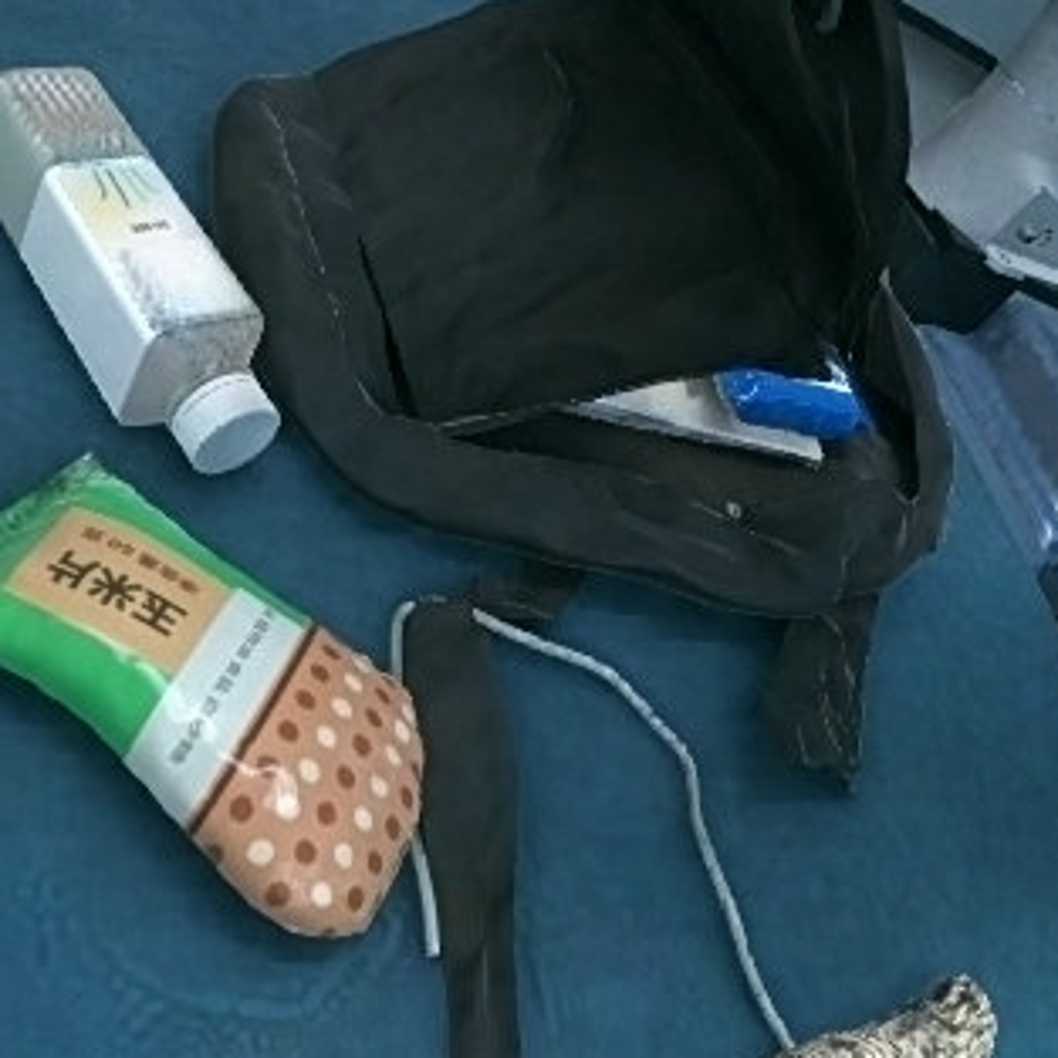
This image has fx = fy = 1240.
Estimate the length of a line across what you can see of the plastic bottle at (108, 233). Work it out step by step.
Real size: about 6.8 cm
Endpoints: (37, 284), (173, 189)
Size in the image = sqrt((173 - 37)^2 + (284 - 189)^2) = 166 px
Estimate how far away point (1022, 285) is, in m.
1.068
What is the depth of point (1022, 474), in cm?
93.6
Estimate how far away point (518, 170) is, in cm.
57.9
